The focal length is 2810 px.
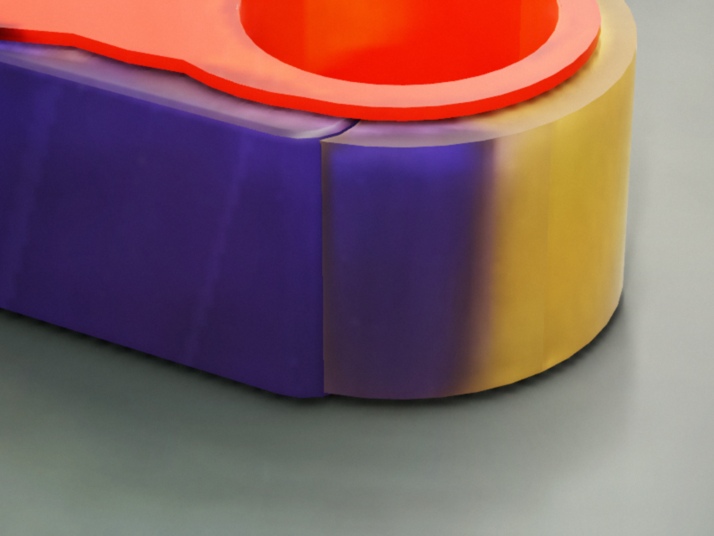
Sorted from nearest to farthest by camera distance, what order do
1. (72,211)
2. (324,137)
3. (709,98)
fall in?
(324,137) → (72,211) → (709,98)

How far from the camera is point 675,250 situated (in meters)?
0.638

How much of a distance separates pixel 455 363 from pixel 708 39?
0.179 metres

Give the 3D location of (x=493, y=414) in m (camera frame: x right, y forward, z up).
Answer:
(0.028, 0.584, -0.031)

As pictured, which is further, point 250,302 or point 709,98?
point 709,98

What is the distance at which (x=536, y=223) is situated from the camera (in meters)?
0.568

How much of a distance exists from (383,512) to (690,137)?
0.166m

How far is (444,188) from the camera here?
21.85 inches

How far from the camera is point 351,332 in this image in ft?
1.883

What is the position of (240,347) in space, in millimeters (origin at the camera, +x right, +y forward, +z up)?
(-24, 584, -17)

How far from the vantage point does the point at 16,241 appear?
60.0 centimetres

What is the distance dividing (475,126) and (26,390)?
11.3cm

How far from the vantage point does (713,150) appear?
67.6cm

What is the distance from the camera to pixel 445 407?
0.586 metres

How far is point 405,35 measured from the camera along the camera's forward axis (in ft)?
2.066

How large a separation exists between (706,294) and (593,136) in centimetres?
6.8

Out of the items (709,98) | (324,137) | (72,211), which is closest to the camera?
(324,137)

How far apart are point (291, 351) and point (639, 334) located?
81 millimetres

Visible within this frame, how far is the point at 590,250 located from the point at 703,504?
0.061m

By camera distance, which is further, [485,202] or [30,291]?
[30,291]

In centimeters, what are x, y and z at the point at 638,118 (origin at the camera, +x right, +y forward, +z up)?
(6.9, 68.9, 3.7)

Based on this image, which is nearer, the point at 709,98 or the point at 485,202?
the point at 485,202

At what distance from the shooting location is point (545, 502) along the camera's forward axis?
0.559 m
